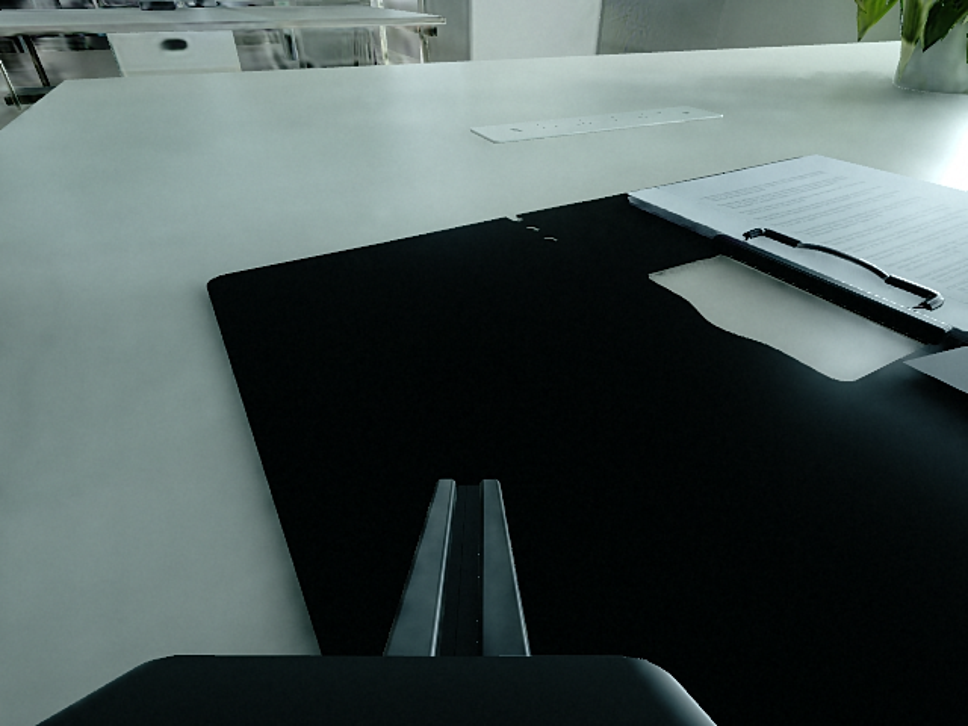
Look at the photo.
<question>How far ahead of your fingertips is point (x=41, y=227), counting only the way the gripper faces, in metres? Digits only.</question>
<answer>0.247</answer>
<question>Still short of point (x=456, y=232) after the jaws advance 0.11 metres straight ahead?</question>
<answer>yes</answer>
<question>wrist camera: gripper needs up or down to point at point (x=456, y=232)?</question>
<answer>up</answer>
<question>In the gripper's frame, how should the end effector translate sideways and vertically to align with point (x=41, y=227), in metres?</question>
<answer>0.280 to the left; 0.071 up</answer>
